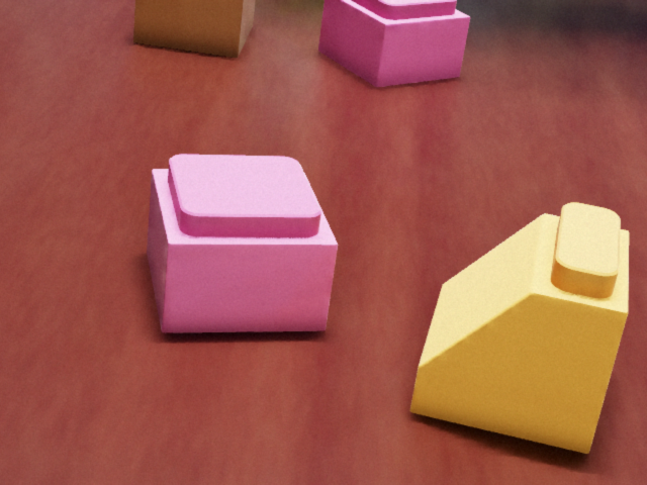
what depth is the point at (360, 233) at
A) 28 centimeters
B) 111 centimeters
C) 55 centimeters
A)
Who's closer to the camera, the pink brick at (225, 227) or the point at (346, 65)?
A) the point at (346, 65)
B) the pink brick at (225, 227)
B)
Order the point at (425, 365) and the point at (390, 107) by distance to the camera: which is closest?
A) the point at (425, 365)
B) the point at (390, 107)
A)
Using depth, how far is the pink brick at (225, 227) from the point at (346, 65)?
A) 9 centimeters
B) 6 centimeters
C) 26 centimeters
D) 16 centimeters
D)
